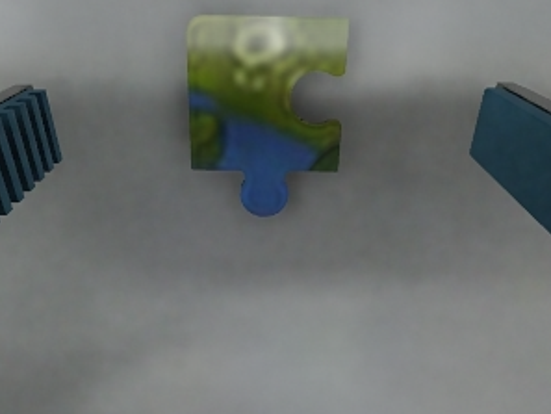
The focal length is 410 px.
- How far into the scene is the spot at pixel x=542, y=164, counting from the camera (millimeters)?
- Around 68 mm.
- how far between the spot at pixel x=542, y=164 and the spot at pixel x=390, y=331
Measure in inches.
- Roughly 3.5 in in a straight line.
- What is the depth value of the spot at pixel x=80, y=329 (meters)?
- Its depth is about 0.140 m.
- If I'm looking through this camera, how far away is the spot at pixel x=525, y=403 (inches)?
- Depth: 6.2 in.
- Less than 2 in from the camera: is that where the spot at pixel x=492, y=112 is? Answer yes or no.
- No
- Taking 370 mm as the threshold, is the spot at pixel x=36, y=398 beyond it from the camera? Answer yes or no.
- No
